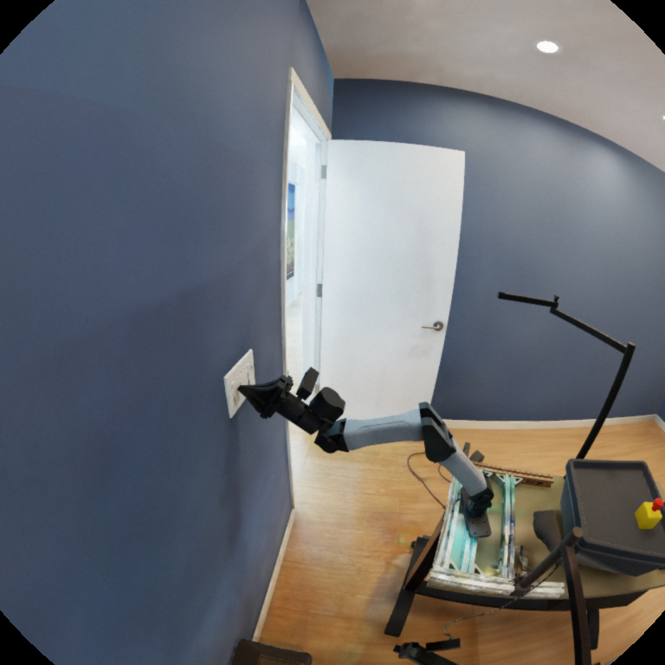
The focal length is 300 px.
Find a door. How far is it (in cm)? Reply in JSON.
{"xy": [402, 209], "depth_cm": 159.5}
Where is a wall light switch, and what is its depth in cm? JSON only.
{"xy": [232, 375], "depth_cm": 66.1}
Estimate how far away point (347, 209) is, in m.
1.64
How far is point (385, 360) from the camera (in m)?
1.95
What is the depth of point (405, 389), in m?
2.01
